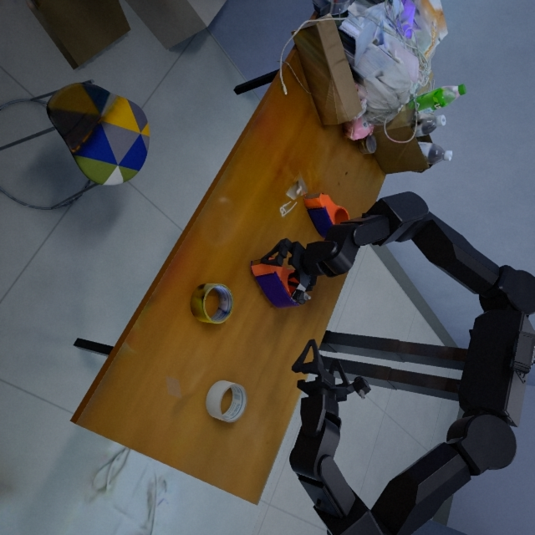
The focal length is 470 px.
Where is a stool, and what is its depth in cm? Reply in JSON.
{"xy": [103, 127], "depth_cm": 122.2}
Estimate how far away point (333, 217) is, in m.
1.30
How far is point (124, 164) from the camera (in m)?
1.27
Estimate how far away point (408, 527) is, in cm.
100.7
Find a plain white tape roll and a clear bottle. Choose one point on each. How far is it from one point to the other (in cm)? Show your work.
Plain white tape roll: pixel (236, 388), depth ~ 109.2 cm
Clear bottle: pixel (424, 129), depth ~ 141.1 cm
Gap across the image ~ 88.6 cm
Depth gap = 141.1 - 109.2 = 31.9 cm
Straight-line distance = sqrt(gap across the image**2 + depth gap**2) = sqrt(88.6**2 + 31.9**2) = 94.2 cm
